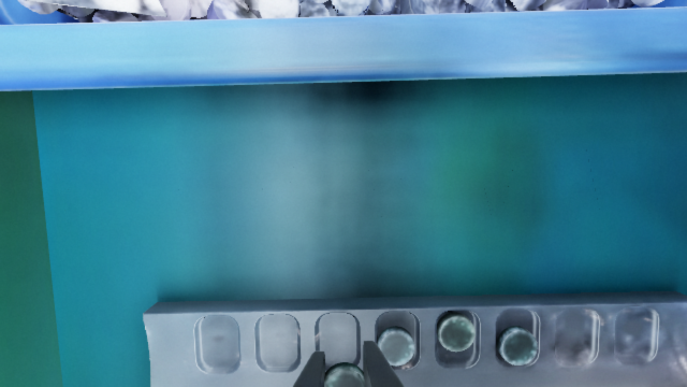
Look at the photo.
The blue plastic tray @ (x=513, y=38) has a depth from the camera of 10 cm.
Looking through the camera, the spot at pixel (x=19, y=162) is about 13 cm away.
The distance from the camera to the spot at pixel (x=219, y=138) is 13 cm.
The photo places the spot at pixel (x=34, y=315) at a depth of 14 cm.
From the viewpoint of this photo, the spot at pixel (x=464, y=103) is 13 cm away.
